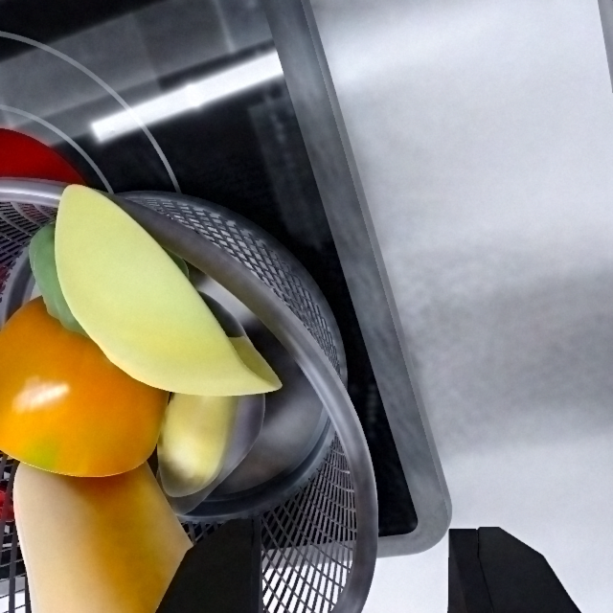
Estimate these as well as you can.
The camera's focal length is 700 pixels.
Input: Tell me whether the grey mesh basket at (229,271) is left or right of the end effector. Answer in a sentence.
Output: Aligning the TCP with the grey mesh basket at (229,271) requires a shift to the left.
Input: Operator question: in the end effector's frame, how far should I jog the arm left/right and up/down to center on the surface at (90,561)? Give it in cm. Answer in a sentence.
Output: In gripper coordinates, pointing the fingers straight at the surface at (90,561) calls for a shift of 4.6 cm left and 1.6 cm down.
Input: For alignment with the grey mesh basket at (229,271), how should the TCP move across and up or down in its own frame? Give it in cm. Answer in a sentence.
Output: Aligning the claw with the grey mesh basket at (229,271) in the gripper frame takes 1.7 cm left and 4.4 cm up.
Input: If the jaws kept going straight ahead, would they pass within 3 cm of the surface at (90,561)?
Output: No.
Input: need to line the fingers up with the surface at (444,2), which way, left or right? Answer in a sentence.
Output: To bring the tool in line with the surface at (444,2), nudge it right.
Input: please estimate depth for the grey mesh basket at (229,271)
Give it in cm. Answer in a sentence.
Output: The picture puts the grey mesh basket at (229,271) at a depth of 9.6 cm.
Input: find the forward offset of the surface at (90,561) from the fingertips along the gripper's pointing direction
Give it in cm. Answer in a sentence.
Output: Counting only the direction the gripper points, the surface at (90,561) is ahead of the jaw tips by 1.9 cm.
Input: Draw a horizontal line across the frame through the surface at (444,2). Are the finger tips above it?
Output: No.
